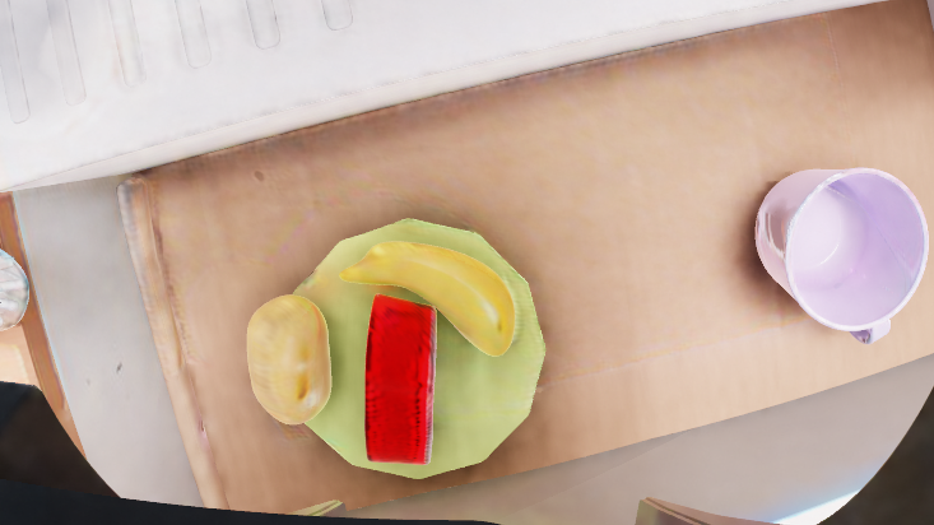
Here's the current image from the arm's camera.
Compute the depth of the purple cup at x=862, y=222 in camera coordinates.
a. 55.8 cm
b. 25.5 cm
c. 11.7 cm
b. 25.5 cm
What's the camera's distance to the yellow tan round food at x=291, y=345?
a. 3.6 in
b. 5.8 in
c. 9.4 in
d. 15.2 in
c. 9.4 in
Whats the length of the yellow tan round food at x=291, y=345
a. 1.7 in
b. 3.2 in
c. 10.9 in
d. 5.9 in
a. 1.7 in
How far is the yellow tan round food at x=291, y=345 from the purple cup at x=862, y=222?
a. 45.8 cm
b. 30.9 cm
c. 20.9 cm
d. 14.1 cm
c. 20.9 cm
